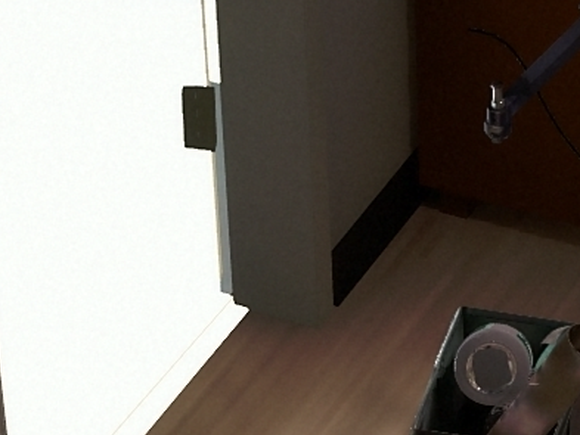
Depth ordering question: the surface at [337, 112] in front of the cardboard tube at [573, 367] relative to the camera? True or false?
false

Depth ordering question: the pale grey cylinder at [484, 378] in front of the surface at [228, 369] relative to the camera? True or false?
true

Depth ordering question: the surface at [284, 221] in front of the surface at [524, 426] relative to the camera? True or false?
false

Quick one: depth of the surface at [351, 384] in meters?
5.57

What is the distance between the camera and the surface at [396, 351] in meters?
5.64

